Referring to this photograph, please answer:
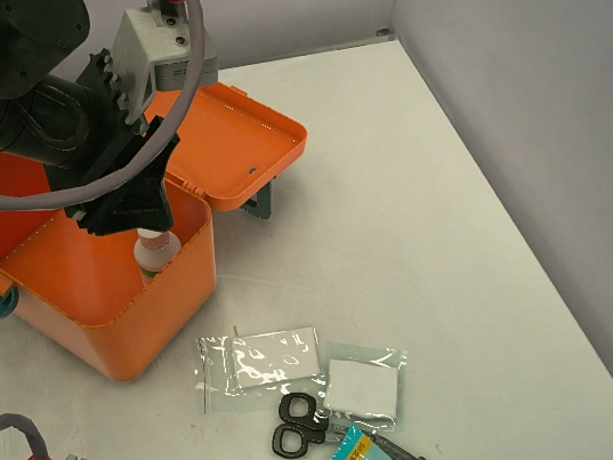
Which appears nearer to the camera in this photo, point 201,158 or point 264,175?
point 264,175

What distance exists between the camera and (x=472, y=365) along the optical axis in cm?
64.3

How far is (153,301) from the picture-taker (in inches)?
22.10

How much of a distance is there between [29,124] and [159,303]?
0.236m

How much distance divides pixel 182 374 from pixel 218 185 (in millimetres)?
191

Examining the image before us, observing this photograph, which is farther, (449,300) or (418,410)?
(449,300)

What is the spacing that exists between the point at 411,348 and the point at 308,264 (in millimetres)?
147

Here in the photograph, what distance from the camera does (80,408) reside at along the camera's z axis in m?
0.604

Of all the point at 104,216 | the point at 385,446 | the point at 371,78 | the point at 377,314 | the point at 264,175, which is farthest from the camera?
the point at 371,78

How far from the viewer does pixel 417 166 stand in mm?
800

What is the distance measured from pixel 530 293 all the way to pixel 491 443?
18.2 centimetres

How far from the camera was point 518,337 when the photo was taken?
66.4cm

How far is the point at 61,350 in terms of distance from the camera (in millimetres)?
636

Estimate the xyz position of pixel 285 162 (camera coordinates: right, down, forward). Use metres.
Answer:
(-0.021, -0.071, 0.665)

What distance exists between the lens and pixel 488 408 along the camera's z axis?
61.8 cm

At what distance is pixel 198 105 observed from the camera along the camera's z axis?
2.416 feet

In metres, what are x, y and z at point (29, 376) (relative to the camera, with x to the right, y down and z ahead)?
(-0.263, 0.139, 0.621)
